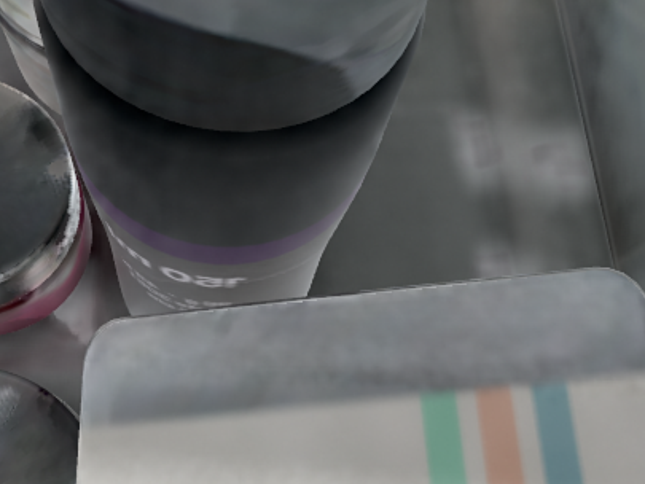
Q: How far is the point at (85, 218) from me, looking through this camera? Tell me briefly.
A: Somewhere near 8.2 inches.
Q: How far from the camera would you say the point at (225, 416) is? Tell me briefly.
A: Depth: 5.5 inches.
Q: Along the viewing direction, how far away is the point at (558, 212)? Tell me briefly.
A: Somewhere near 8.9 inches.
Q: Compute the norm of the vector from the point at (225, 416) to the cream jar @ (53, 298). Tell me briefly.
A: Roughly 3.5 inches.
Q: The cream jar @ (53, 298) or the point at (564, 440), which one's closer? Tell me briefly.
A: The point at (564, 440), it seems.
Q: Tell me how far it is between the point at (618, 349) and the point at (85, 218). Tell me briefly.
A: Looks like 4.9 inches.
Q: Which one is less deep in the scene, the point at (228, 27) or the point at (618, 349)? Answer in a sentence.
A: The point at (228, 27) is nearer.
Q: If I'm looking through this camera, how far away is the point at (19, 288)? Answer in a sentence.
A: The depth is 7.6 inches.
